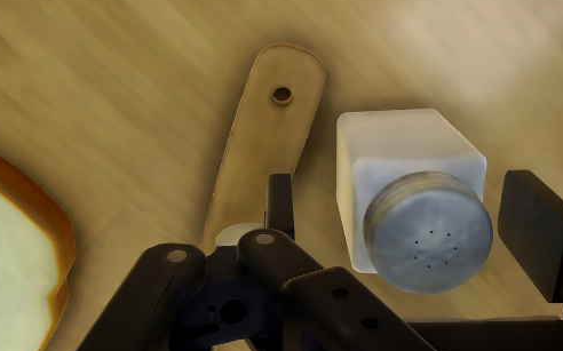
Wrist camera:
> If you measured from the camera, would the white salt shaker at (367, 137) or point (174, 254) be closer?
point (174, 254)
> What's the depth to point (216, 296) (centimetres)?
approximately 11 centimetres
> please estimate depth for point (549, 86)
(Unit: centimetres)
approximately 19 centimetres
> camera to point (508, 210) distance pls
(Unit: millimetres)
approximately 161 millimetres
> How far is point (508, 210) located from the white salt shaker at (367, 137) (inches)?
approximately 2 inches
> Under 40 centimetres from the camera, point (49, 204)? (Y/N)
Y
